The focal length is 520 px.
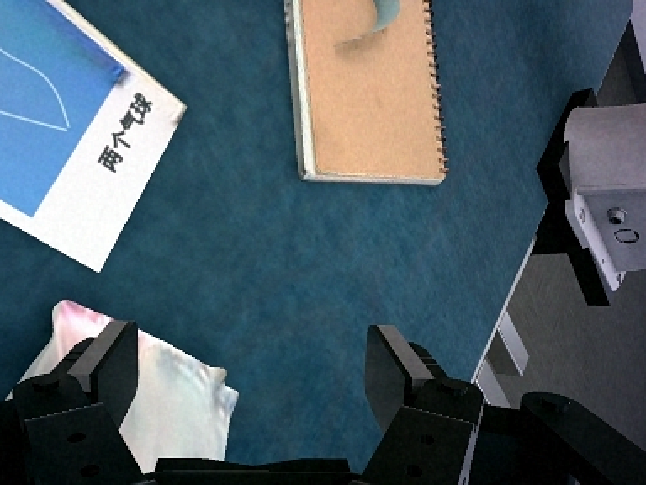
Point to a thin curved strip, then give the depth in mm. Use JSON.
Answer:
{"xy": [391, 12], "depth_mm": 366}

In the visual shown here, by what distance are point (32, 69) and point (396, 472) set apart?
0.211 meters

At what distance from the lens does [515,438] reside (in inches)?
4.10

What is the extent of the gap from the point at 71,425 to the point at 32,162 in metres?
0.159

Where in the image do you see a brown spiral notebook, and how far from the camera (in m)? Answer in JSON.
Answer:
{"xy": [389, 85], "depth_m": 0.379}

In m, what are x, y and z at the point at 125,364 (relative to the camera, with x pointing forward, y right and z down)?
(0.132, -0.051, 0.032)

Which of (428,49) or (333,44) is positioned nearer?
(333,44)

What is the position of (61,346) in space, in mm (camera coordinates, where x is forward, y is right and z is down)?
(184, -95, 38)

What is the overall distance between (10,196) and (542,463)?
0.198 metres

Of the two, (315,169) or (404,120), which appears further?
(404,120)

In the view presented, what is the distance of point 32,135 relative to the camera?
20.4 cm

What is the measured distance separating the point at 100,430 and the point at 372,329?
0.085m

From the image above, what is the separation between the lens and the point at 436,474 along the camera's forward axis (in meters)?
0.074

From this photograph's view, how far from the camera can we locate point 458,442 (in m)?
0.082

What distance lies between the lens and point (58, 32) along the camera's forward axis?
0.704 ft

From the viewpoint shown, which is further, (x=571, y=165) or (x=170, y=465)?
(x=571, y=165)

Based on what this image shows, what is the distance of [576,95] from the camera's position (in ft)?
2.203

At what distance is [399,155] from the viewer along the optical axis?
38.1 centimetres

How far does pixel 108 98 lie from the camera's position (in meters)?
0.229
